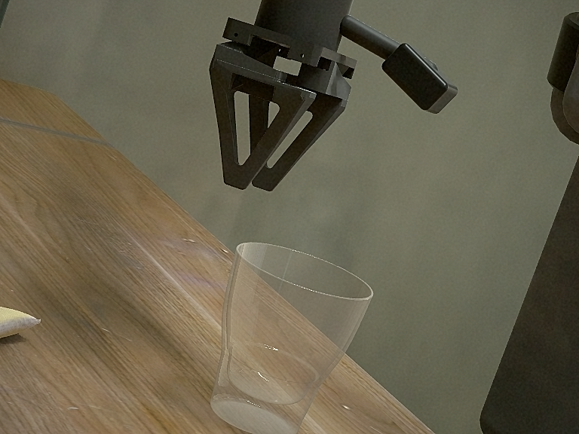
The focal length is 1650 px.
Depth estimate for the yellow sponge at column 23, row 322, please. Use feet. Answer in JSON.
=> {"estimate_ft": 3.5}
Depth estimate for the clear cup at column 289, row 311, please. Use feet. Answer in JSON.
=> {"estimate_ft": 3.3}
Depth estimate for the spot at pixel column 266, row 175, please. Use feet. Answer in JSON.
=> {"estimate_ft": 3.6}
